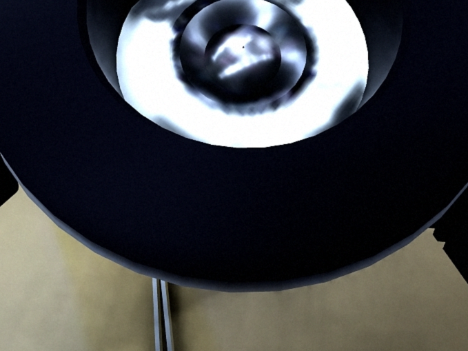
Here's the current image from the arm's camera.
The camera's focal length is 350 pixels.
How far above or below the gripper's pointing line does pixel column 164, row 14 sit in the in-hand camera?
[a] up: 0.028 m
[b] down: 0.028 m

[a]

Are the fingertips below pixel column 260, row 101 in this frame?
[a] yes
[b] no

[a]

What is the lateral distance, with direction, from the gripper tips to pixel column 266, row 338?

Right: 0.012 m

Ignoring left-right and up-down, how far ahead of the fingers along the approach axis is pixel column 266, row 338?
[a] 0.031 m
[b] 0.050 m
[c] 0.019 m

[a]

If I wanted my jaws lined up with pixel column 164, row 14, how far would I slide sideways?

Left: 0.014 m

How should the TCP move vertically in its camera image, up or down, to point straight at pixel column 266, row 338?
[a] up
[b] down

[b]

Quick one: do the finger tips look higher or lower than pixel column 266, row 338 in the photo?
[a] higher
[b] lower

[a]

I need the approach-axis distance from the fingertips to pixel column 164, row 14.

0.017 m

